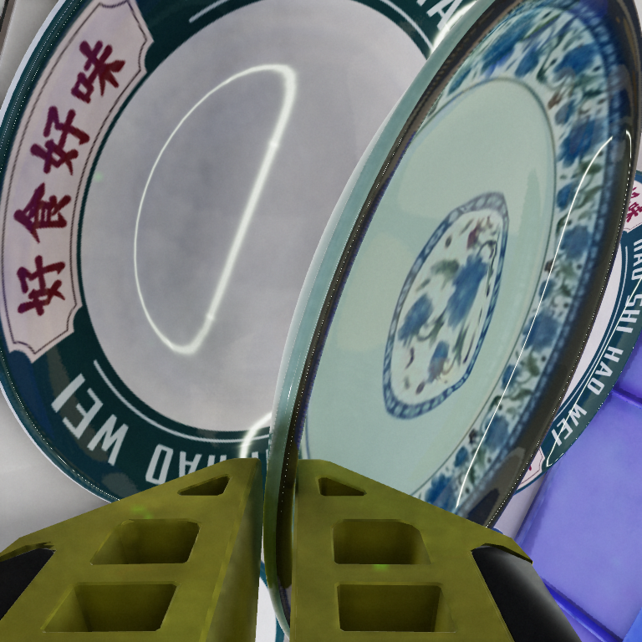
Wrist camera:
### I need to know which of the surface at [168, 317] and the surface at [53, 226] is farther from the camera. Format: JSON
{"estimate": "surface at [168, 317]"}

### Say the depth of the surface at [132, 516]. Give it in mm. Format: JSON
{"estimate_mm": 77}

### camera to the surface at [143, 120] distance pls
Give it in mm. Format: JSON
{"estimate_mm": 141}

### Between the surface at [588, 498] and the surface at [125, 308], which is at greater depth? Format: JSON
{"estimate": "surface at [588, 498]"}

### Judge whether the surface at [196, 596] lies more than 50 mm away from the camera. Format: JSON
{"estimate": true}

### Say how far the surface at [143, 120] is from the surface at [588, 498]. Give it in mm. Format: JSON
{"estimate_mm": 373}

